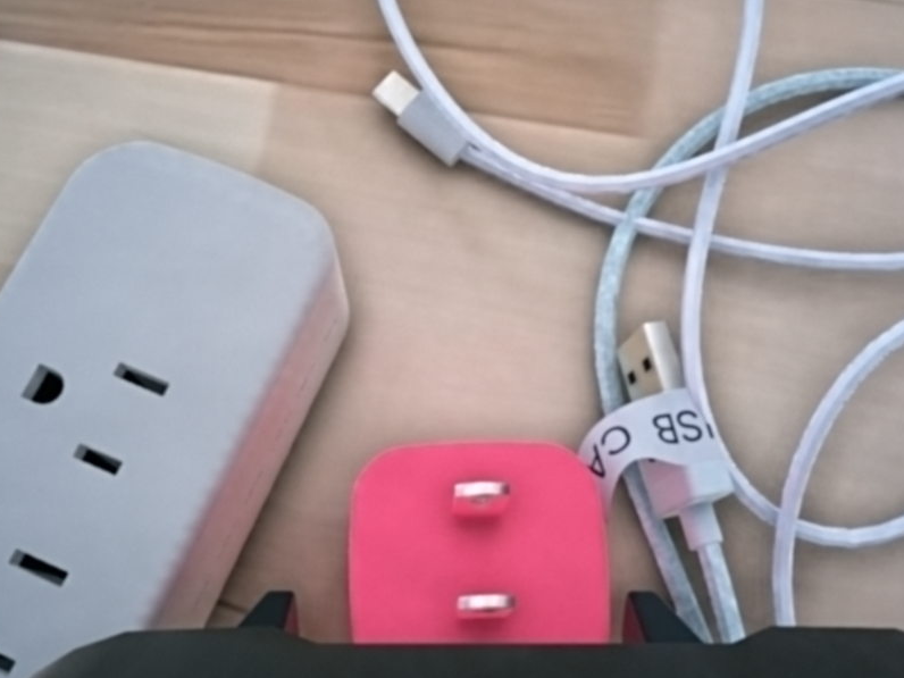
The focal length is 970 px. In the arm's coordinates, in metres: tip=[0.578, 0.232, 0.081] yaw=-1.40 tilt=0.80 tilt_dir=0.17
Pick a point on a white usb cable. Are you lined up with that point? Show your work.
White usb cable: at (435, 123)
Where the gripper would land if it went straight down: (458, 624)
Offset right in the image: about -0.004 m
Offset up in the image: about 0.090 m
Image right, in the arm's axes = (cos(yaw), sin(yaw)) = (cos(-1.40), sin(-1.40)) = (0.170, -0.985)
Image up, in the arm's axes = (-sin(yaw), cos(yaw)) = (0.985, 0.170)
Move = offset right * image right + offset up * image up = -0.004 * (0.170, -0.985) + 0.090 * (0.985, 0.170) = (0.088, 0.019) m
Goal = tip + move = (0.578, 0.232) + (0.088, 0.019) = (0.666, 0.251) m
Distance to move = sqrt(0.088^2 + 0.019^2) = 0.090 m
Lined up (within 0.02 m)? 0.090 >= 0.02, so no
